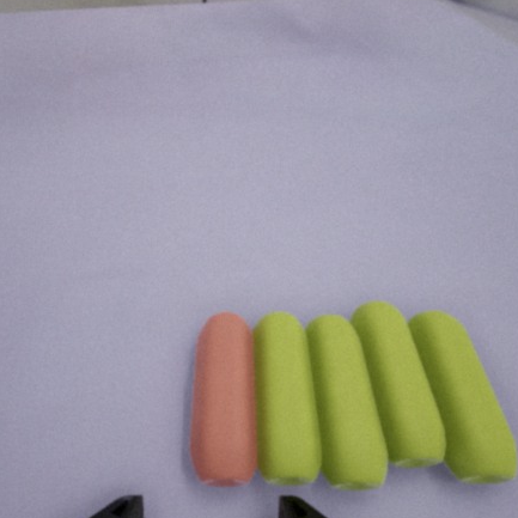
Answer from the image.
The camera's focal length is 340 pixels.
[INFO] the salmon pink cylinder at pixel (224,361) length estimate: 5 centimetres
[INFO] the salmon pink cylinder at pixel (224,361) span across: 2 centimetres
